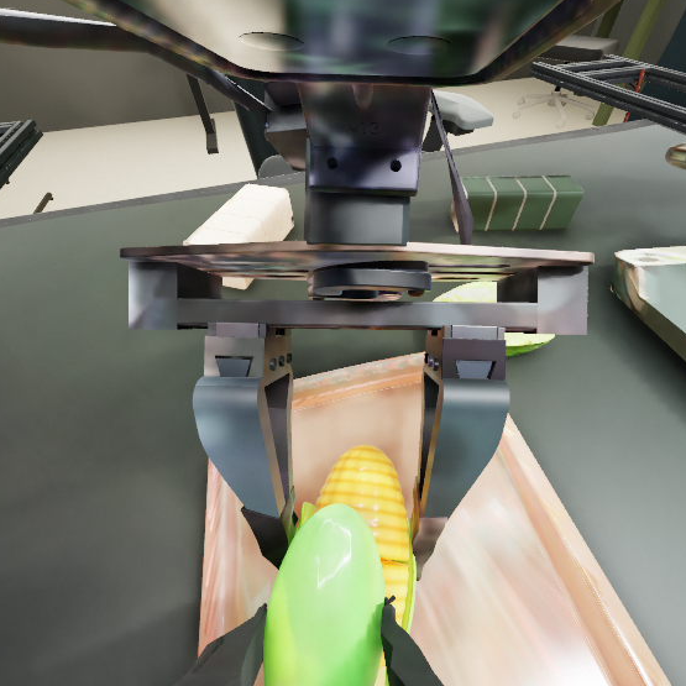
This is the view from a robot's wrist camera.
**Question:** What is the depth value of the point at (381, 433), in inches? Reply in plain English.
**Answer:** 7 inches or so.

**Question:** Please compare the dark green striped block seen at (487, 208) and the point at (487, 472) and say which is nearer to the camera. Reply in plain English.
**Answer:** Should be the point at (487, 472).

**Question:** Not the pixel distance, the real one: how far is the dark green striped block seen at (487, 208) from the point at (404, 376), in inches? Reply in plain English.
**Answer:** About 7 inches, straight-line.

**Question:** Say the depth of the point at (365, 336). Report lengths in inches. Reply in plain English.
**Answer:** The depth is 9 inches.

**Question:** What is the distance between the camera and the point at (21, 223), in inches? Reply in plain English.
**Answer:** The depth is 13 inches.

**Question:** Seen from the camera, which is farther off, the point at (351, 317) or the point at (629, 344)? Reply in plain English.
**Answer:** The point at (629, 344) is further.

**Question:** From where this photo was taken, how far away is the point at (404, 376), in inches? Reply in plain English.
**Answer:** It's 7 inches away.

